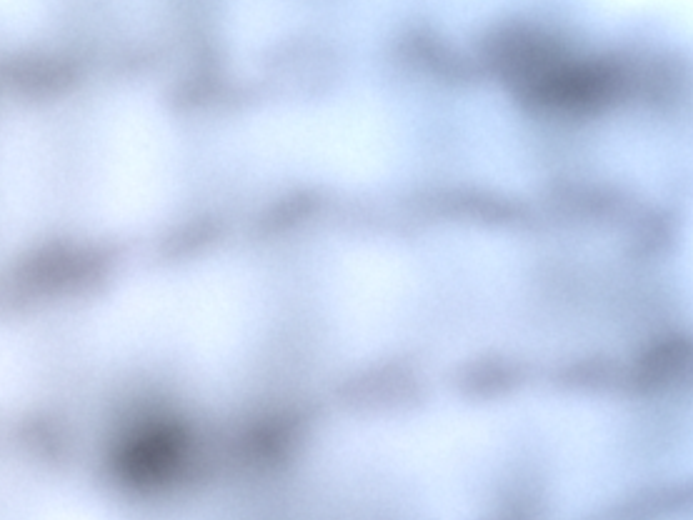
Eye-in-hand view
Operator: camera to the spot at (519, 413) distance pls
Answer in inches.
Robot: The spot at (519, 413) sits about 4.0 in away.
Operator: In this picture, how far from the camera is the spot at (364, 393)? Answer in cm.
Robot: Depth: 10.1 cm.
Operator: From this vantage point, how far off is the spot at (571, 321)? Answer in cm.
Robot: The spot at (571, 321) sits about 9.9 cm away.
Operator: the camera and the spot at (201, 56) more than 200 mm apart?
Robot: Nope.
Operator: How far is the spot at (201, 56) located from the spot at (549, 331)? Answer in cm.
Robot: Roughly 2.0 cm in a straight line.
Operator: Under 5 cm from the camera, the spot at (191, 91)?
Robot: Nope.
